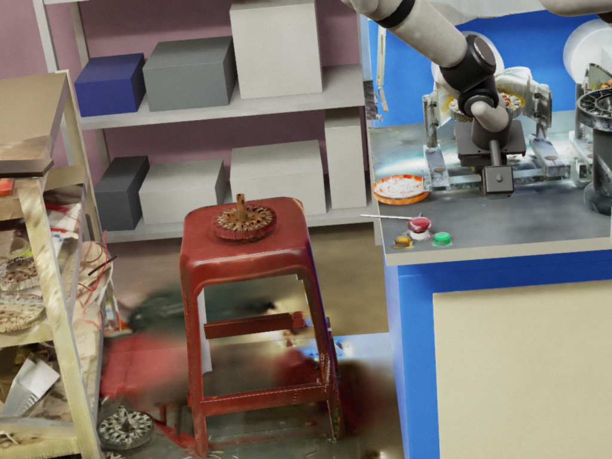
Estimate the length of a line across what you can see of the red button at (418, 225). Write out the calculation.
Physical size ≈ 3.8 cm
Edges: (407, 225), (430, 225)
Size in the image = 430 - 407 = 23 px
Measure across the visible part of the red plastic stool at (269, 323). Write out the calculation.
Physical size ≈ 33.1 cm
Edges: (186, 334), (325, 316)
Size in the image = √((325 - 186)² + (334 - 316)²) = 140 px
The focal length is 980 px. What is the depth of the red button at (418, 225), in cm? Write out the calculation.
Depth = focal length × physical size / size in the image = 980 × 3.8 / 23 = 161.9 cm
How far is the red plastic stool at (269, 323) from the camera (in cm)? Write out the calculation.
Depth = focal length × physical size / size in the image = 980 × 33.1 / 140 = 231.7 cm
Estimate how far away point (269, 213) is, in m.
2.36
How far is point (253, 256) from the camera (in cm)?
225.7
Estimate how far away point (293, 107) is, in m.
3.19
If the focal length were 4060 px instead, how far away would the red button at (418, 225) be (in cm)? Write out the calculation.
Depth = focal length × physical size / size in the image = 4060 × 3.8 / 23 = 670.8 cm
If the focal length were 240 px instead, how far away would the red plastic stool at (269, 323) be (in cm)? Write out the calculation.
Depth = focal length × physical size / size in the image = 240 × 33.1 / 140 = 56.7 cm
